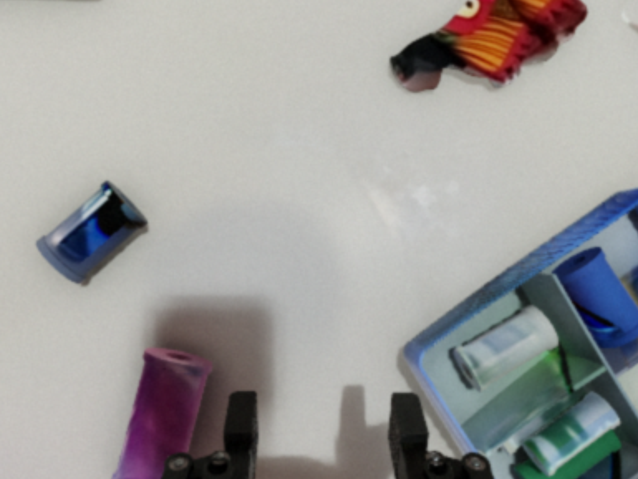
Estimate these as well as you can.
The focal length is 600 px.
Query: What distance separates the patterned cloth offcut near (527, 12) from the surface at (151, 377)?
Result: 20 centimetres
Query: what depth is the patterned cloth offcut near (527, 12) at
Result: 25 centimetres
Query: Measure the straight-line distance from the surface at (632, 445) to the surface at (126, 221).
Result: 21 centimetres
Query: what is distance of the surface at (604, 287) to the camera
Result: 23 centimetres
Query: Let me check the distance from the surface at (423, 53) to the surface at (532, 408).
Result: 14 centimetres
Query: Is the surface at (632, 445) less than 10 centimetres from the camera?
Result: No
